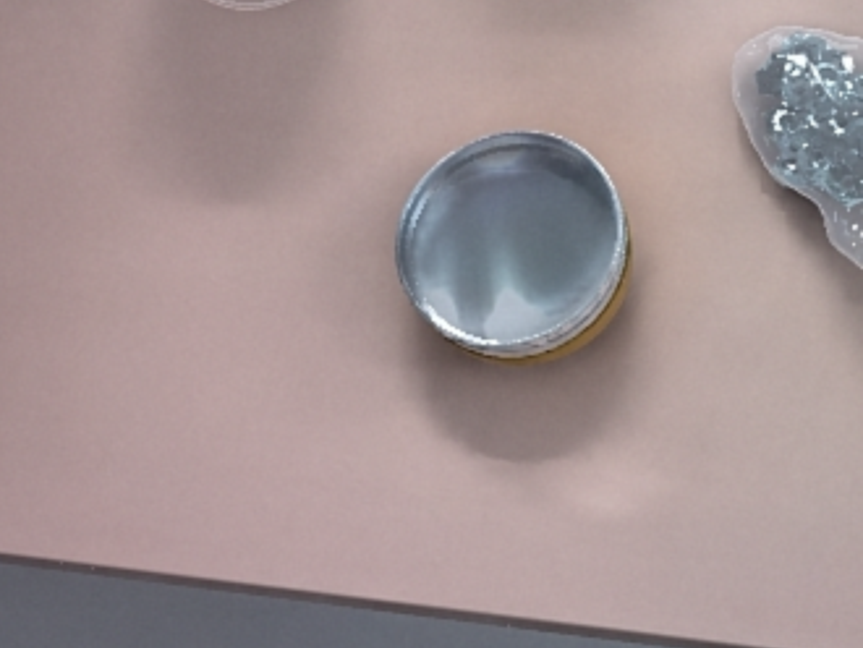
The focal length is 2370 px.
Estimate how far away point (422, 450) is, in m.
0.905
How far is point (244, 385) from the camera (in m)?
0.932
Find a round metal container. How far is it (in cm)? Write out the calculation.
Position in the image: (466, 249)
Opposite edges: (395, 239), (621, 239)
Apparent span = 621 - 395 = 226 px
True span ≈ 8.5 cm
Distance from the camera = focal length * true span / apparent span = 2370 * 8.5 / 226 = 89.1 cm
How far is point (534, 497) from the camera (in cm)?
88.7
